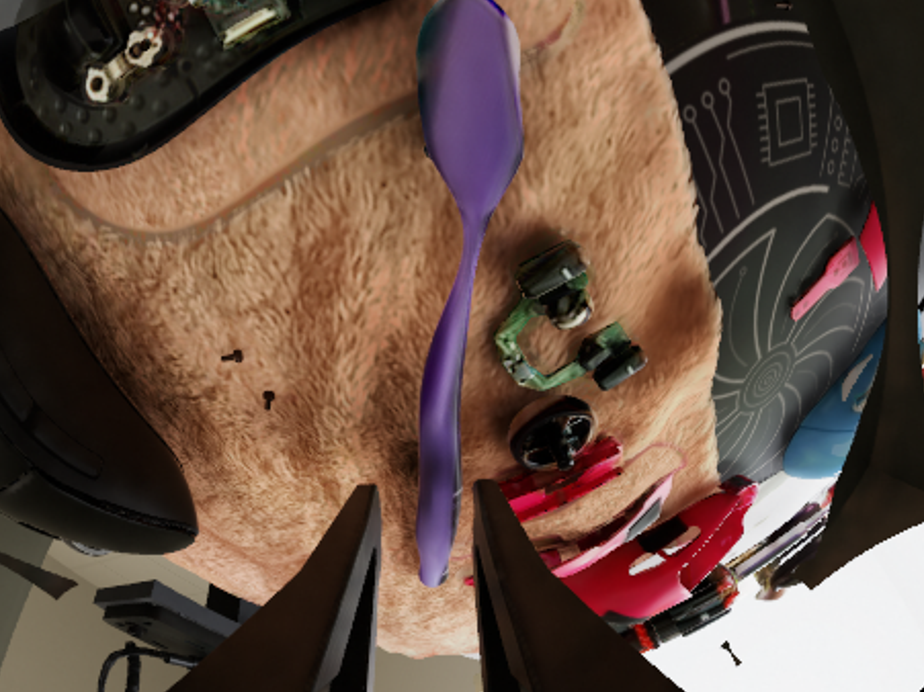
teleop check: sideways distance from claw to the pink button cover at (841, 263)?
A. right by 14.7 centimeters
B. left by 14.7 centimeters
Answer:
A.
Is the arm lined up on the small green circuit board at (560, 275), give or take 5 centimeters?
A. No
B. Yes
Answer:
A.
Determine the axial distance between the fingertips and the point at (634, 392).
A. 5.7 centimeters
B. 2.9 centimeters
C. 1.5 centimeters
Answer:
C.
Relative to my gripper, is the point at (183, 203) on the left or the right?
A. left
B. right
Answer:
A.
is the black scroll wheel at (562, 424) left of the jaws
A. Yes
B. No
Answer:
B.
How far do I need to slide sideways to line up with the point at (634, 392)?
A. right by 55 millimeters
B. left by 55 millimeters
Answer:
A.
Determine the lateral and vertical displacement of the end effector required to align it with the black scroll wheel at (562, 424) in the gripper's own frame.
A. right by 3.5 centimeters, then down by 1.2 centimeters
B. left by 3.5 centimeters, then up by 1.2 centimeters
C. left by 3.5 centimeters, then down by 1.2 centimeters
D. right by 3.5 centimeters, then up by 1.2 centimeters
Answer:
D.
